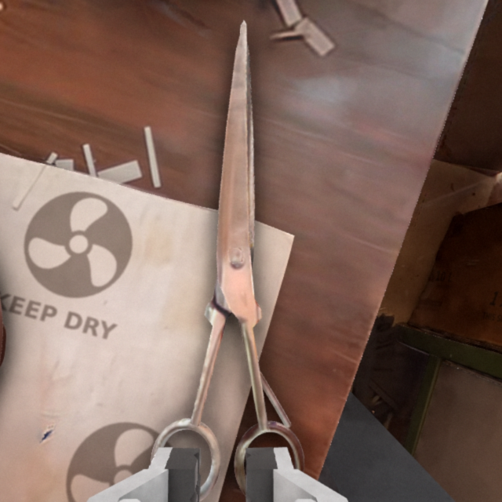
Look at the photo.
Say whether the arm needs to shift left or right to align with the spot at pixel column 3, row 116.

left

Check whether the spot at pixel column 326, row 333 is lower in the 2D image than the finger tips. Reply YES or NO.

NO

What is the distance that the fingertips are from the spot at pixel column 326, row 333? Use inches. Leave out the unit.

2.4

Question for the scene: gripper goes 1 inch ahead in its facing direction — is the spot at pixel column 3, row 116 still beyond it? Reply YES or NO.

NO

